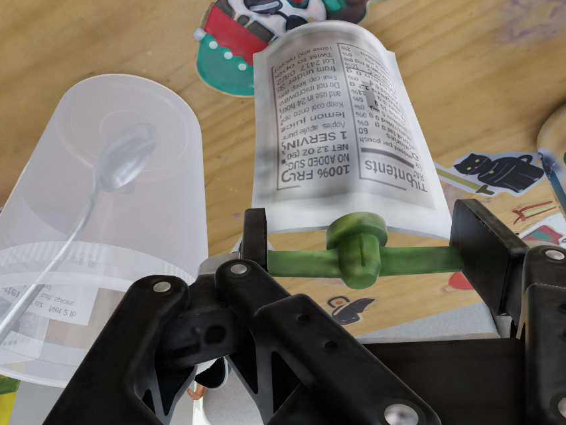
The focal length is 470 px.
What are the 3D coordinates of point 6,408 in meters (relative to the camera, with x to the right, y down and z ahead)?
(-0.832, 0.588, 1.390)

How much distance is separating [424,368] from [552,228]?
36.8cm

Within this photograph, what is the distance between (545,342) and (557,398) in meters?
0.013

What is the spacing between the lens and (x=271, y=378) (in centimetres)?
9.7

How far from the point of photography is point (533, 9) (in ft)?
0.799

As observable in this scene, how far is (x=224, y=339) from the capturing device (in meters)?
0.117

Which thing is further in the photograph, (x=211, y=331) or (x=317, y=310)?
(x=211, y=331)

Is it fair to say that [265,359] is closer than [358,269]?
Yes

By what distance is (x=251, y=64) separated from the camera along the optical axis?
0.844 ft

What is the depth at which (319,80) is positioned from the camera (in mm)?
192

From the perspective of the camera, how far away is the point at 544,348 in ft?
0.273

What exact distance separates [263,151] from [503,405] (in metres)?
0.129

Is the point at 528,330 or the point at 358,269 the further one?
the point at 358,269

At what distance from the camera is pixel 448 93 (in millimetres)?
282

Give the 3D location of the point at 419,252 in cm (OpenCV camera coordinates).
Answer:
(4.4, 1.3, 15.7)

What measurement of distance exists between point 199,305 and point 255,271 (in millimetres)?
16

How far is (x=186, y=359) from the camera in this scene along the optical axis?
115mm
